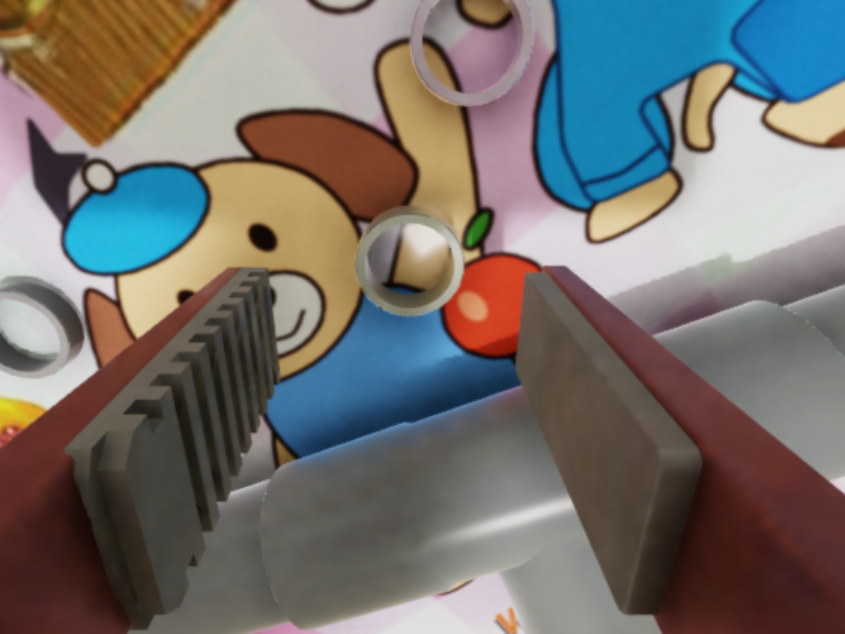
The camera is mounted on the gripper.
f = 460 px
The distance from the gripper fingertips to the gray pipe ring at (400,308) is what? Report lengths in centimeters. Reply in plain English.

Measured from the fingertips, the gray pipe ring at (400,308) is 3.0 cm away.

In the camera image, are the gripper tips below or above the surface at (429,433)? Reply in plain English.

In the camera image, the gripper tips are above the surface at (429,433).

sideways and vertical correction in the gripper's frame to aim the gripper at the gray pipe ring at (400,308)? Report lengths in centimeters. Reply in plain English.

To center the gray pipe ring at (400,308) on the tool axis, the gripper moves 0.1 cm right and 1.0 cm down.

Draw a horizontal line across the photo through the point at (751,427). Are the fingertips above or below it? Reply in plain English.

In the photo, the fingertips are above the point at (751,427).

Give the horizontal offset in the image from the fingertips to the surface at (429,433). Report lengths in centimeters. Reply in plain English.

Taken left-right from the claw, the surface at (429,433) is located 0.7 cm right.

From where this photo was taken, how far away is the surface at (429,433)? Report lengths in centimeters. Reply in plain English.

The camera sees the surface at (429,433) at a depth of 10.4 cm.

